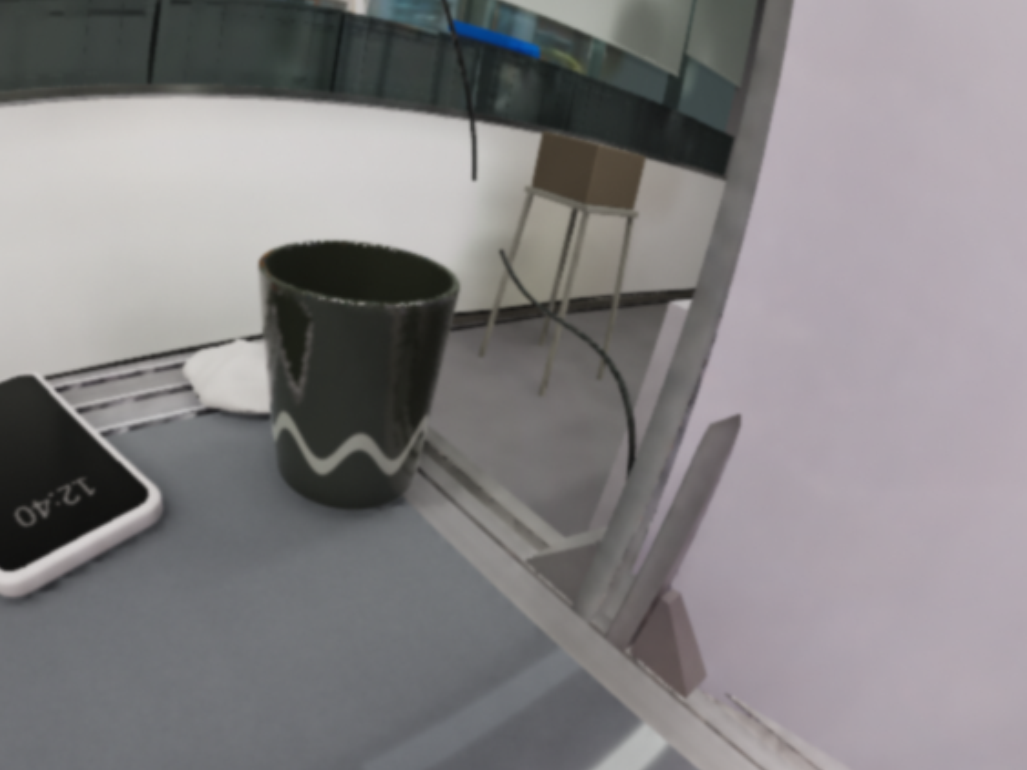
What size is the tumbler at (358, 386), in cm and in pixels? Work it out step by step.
Real span ≈ 12.0 cm
Edges: (358, 243), (358, 509)
Apparent span = 509 − 243 = 266 px
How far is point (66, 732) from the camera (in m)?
0.133
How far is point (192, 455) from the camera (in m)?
0.263
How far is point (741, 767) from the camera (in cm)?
16.0
